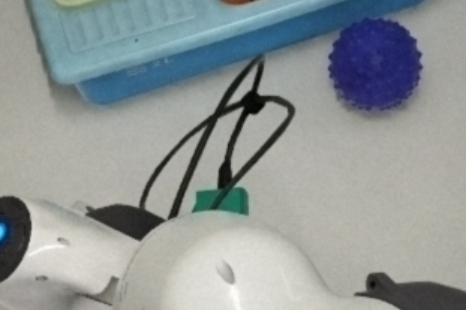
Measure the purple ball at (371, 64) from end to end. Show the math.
Actual size ≈ 8.5 cm
Edges: (330, 64), (422, 64)
Size in pixels = 422 − 330 = 92 px
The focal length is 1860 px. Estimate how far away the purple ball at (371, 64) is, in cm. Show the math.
Distance from the camera = focal length × actual size / size in pixels = 1860 × 8.5 / 92 = 171.8 cm
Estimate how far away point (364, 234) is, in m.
1.682
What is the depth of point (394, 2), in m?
1.776
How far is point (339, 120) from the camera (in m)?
1.749
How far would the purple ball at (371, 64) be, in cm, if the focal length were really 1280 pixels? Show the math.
Distance from the camera = focal length × actual size / size in pixels = 1280 × 8.5 / 92 = 118.3 cm
